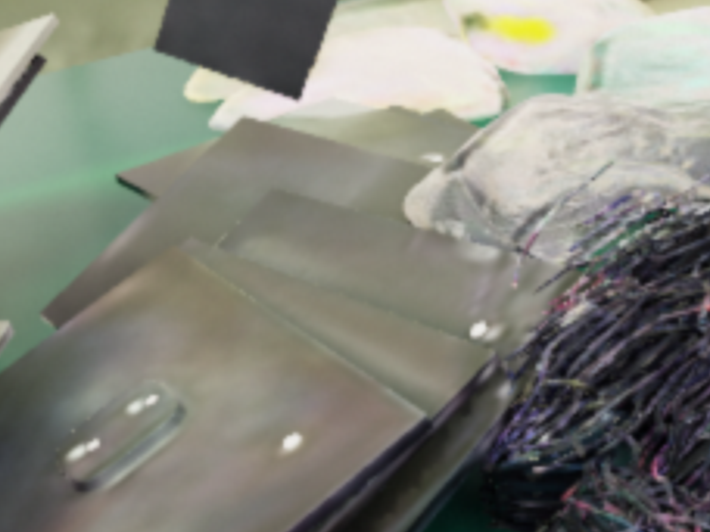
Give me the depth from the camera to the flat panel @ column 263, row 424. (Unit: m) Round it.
~0.76 metres
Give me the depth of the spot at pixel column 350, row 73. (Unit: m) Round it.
~1.64 metres
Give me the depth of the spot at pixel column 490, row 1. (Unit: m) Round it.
~1.74 metres
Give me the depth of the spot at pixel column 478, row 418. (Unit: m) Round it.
~0.71 metres
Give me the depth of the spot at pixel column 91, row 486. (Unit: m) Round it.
~0.79 metres
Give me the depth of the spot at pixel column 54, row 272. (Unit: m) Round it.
~1.32 metres
